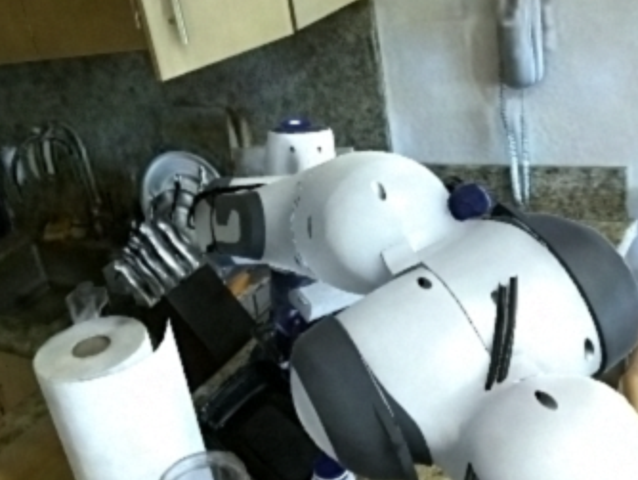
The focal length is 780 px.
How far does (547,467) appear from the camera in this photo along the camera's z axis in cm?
38.8

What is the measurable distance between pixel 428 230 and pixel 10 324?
157.9 cm

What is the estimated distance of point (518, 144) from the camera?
1.61 meters

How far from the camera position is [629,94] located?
58.19 inches

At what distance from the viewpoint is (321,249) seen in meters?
0.54

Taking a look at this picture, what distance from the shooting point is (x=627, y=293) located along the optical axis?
0.48m

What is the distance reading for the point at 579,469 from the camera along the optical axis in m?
0.39

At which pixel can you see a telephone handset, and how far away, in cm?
(514, 60), 148.0 cm

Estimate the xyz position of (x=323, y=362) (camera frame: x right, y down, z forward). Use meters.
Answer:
(0.001, 0.072, 0.463)

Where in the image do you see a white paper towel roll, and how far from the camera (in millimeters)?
[119, 444], 854 millimeters

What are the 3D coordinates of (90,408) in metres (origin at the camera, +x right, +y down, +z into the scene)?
(-0.253, 0.186, 0.831)

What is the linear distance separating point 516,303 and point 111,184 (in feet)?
6.35

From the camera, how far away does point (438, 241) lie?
1.692 feet

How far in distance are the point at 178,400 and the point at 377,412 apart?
1.655 ft

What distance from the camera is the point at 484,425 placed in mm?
417
